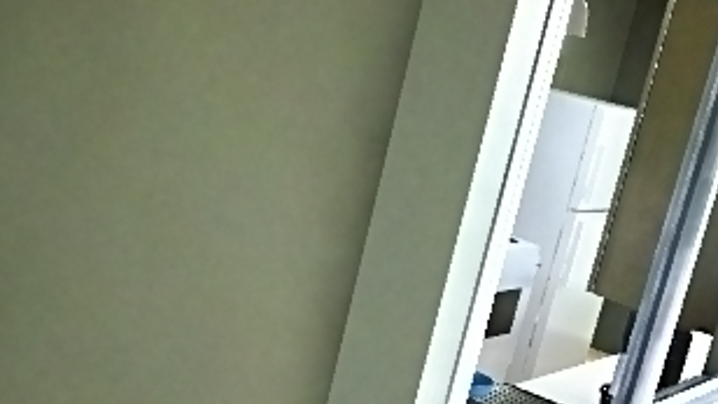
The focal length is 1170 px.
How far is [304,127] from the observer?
5.208 ft

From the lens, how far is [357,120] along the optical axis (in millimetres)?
1537

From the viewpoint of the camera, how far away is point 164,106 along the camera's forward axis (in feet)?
5.700

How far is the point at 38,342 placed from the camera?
190.6cm

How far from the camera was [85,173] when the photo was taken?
1.837 metres

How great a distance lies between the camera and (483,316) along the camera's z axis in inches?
60.99

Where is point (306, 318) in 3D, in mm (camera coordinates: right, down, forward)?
(-72, 159, 1586)

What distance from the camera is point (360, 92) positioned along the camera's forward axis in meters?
1.535

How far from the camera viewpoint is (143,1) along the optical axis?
1761 mm

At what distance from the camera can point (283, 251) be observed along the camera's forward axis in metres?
1.609

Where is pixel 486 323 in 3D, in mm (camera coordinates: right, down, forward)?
(170, 163, 1561)

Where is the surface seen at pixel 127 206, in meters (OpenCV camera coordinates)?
(-0.357, 0.007, 1.784)
